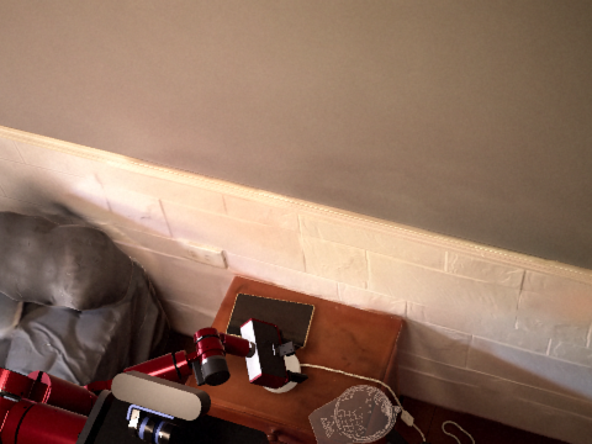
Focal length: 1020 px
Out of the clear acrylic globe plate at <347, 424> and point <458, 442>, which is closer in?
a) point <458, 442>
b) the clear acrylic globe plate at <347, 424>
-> b
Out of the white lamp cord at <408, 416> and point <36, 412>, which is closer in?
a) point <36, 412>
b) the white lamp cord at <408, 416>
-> a
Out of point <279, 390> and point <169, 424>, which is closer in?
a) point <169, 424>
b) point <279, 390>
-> a
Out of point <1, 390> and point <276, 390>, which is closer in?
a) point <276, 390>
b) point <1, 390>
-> b
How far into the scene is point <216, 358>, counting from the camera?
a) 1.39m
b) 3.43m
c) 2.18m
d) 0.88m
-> c
